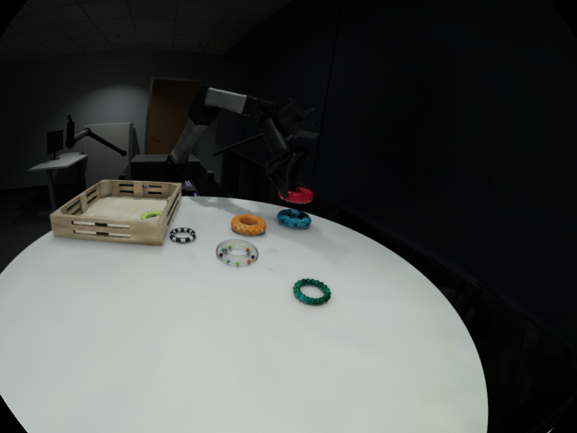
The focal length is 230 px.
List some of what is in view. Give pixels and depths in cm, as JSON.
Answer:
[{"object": "dark green ring", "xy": [325, 295], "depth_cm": 36.3}, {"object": "orange ring", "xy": [240, 227], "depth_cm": 53.0}, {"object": "wooden tray", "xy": [107, 216], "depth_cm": 47.4}, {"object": "blue ring", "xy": [296, 221], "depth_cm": 61.5}, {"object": "red ring", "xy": [298, 195], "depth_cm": 58.9}, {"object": "clear ring", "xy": [226, 246], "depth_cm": 44.1}]

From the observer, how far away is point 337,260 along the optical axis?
0.504 metres

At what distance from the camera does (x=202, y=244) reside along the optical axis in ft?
1.514

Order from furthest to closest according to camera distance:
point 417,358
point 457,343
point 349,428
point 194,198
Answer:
point 194,198, point 457,343, point 417,358, point 349,428

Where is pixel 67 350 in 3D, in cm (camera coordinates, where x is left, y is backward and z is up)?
(26.4, -15.4, -16.0)

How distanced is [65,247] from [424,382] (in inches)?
25.97

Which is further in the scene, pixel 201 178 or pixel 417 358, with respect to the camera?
pixel 201 178

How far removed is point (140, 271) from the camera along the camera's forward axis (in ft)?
1.100

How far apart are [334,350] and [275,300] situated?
0.404 ft

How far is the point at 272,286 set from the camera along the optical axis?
0.381 metres

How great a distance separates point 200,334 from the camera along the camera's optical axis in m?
0.256

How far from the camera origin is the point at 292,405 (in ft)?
0.617

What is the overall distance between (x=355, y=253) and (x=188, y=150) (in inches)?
26.67

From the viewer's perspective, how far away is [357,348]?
275mm

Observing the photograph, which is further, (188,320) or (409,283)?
(409,283)

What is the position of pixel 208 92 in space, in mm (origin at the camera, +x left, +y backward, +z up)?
(255, -641, 393)

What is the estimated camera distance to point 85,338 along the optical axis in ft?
0.601

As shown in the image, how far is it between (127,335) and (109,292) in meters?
0.094
